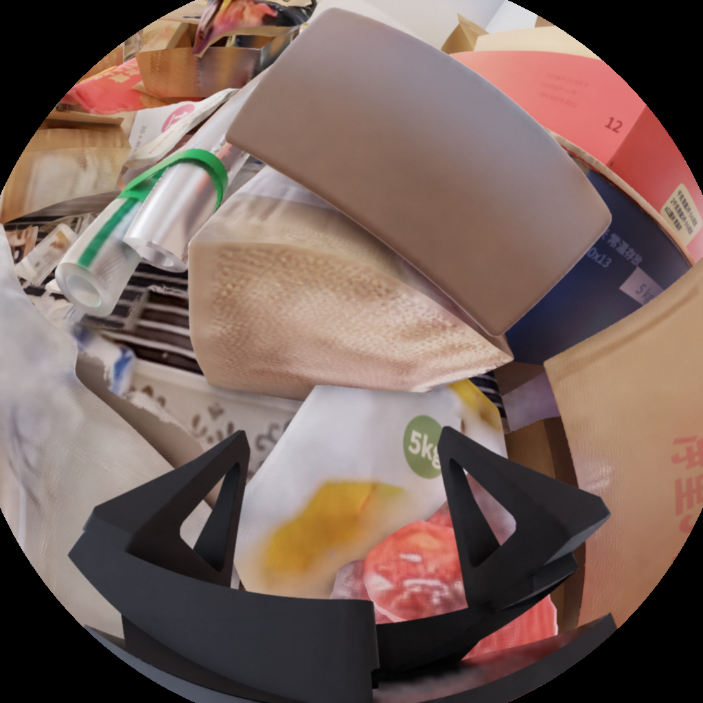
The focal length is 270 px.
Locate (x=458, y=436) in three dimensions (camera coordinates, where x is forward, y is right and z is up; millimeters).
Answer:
(95, 42, -34)

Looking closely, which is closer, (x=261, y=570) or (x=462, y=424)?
(x=261, y=570)

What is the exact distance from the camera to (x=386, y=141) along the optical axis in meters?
0.063

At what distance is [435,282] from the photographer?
3.39 inches

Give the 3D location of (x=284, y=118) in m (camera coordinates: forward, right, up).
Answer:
(0.062, -0.022, 0.078)

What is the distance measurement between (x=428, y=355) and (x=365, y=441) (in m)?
0.071

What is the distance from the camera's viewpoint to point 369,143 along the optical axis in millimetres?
64

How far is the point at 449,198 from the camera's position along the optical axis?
68 mm

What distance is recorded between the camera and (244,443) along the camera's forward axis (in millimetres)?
106

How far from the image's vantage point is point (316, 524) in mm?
136

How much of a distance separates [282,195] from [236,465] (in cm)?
12.3

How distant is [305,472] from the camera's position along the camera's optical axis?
0.143 meters

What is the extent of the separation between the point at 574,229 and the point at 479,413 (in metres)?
0.210

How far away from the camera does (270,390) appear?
0.180m

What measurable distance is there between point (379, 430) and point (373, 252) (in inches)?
4.81

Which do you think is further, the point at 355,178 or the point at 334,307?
the point at 334,307

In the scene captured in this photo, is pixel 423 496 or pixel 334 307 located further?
pixel 423 496
